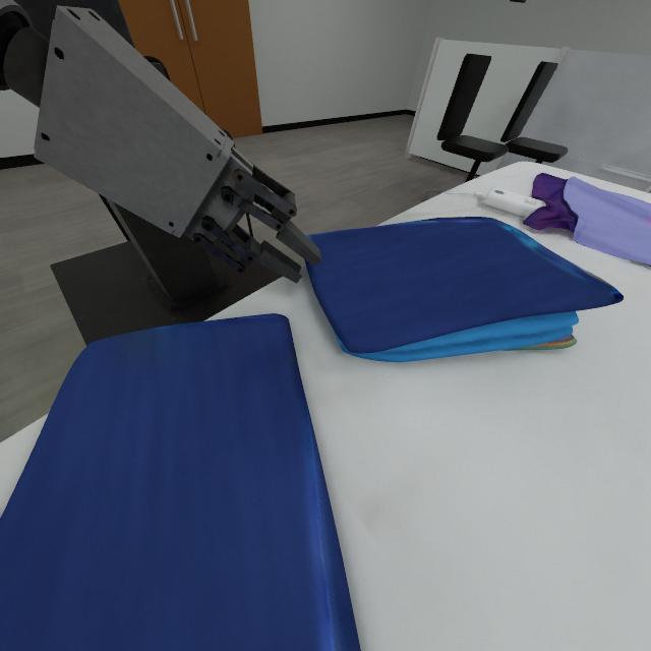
Question: How far from the point at (55, 639) is the white power bank at pixel (509, 205)?
Answer: 0.862 metres

Question: Tell me how far into the scene the white power bank at pixel (509, 205) sits, measured from the camera.
Answer: 0.561 metres

Question: What distance separates the point at (55, 639) from the camera?
Answer: 0.134 metres

Question: For the point at (257, 431) and the point at (461, 339), which is farther from the camera?
Answer: The point at (461, 339)

Question: What's the depth to the point at (465, 286)?
Answer: 0.300 metres

